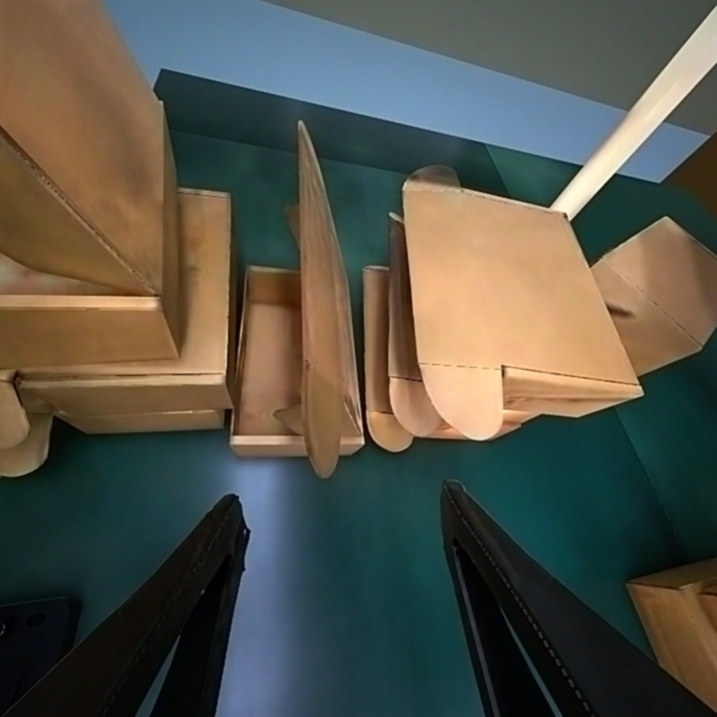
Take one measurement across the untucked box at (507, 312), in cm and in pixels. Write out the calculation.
Physical span ≈ 20.2 cm
Edge pixels: (467, 189), (541, 413)
Span in pixels = √((541 − 467)² + (413 − 189)²) = 236 px
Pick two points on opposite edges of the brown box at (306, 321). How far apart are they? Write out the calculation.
Physical span ≈ 23.4 cm
Edge pixels: (295, 456), (319, 168)
Span in pixels = √((319 − 295)² + (456 − 168)²) = 289 px
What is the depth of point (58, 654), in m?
0.20
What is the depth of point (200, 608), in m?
0.08
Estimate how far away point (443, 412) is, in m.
0.19
